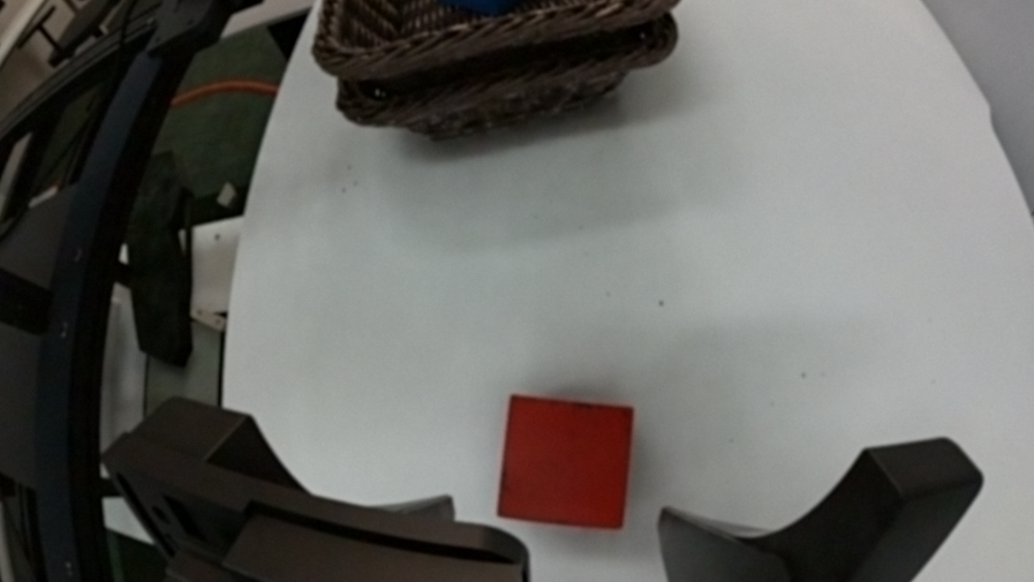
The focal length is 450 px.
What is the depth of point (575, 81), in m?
0.213
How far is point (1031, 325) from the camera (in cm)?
24.4
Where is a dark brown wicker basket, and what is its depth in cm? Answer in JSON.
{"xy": [575, 75], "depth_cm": 20.9}
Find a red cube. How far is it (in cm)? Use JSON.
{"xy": [579, 443], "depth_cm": 16.9}
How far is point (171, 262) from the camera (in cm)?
48.2
